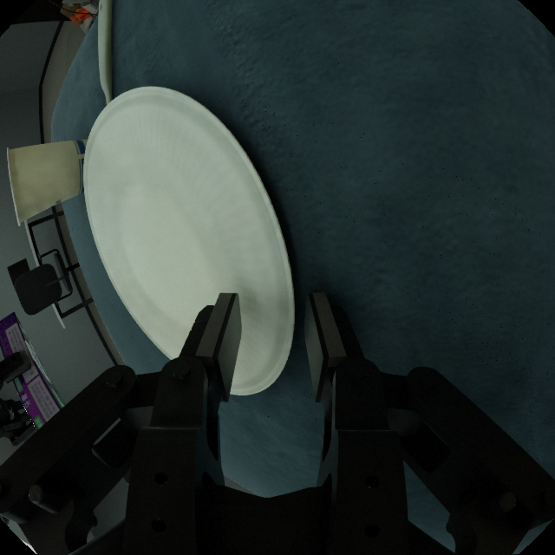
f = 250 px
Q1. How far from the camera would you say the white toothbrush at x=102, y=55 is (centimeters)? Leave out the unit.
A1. 10.5

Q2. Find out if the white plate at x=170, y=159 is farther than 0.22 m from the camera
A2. no

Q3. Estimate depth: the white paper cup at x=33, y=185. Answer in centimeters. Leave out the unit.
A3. 12.4

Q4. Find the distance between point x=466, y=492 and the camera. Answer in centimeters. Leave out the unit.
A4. 3.5

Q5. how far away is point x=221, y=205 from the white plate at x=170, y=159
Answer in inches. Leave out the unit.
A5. 1.4

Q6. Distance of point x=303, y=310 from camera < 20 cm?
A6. yes

